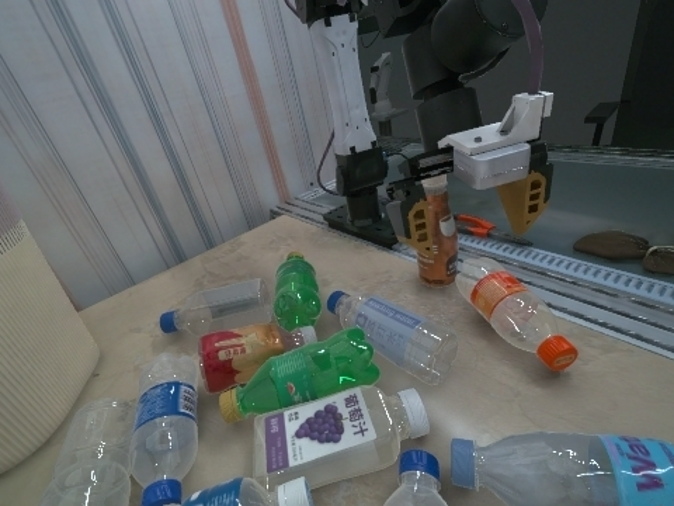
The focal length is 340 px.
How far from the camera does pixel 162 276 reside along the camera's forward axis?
2.234 ft

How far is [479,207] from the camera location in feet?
2.24

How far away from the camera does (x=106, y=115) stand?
62.8cm

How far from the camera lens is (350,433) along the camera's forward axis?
0.29m

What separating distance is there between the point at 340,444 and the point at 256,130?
727 millimetres

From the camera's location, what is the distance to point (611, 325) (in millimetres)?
385

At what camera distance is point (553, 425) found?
30.2cm

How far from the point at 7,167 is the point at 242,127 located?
42.6cm

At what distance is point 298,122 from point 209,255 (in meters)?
0.41

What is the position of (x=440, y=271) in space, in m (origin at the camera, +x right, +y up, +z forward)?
(0.142, -0.026, 0.475)

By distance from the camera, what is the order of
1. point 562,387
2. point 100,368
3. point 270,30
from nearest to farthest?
point 562,387, point 100,368, point 270,30

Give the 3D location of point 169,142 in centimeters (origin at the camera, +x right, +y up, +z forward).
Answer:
(-34.6, 22.8, 70.6)

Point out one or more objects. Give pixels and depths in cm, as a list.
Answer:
- green plastic bottle [332, 368]: 33.3 cm
- clear plastic bottle [500, 288]: 38.4 cm

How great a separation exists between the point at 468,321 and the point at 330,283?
21.6 cm

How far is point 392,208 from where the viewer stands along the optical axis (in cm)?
33.5

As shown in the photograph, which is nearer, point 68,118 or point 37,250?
point 37,250

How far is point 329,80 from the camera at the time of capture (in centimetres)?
54.6

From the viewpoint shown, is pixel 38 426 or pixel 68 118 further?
pixel 68 118
